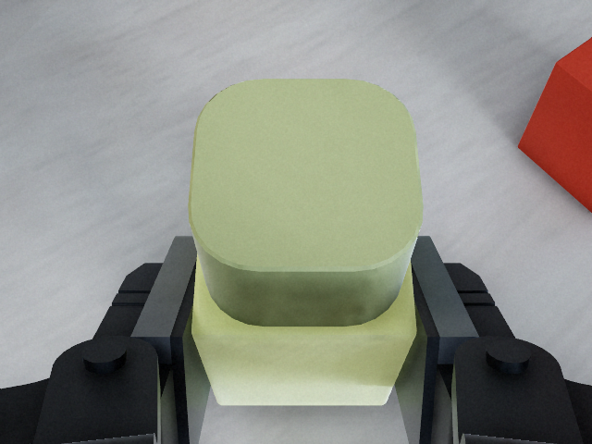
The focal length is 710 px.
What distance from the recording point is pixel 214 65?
18.2 cm

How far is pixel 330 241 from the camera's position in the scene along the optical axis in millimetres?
82

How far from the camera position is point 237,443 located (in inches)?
5.39

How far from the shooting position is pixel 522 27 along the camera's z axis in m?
0.187

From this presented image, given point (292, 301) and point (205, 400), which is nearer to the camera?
point (292, 301)

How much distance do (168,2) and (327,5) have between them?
4.3 cm

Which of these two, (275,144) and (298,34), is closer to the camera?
(275,144)

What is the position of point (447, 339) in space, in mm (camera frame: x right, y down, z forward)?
(19, 15, 90)

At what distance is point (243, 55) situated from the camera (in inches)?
7.24

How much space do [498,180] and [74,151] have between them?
10.1 centimetres

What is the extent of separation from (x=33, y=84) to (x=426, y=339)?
132 millimetres

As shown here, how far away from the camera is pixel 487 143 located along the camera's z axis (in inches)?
6.68

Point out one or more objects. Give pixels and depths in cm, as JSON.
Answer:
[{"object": "yellow-green hollow block", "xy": [280, 166], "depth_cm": 8.6}]

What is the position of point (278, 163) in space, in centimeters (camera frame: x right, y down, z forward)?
(-0.2, -0.7, 8.7)

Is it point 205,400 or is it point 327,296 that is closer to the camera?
point 327,296

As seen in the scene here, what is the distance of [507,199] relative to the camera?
16.2cm

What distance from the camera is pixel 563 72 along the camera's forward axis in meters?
0.142

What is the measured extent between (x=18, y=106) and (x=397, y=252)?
130mm
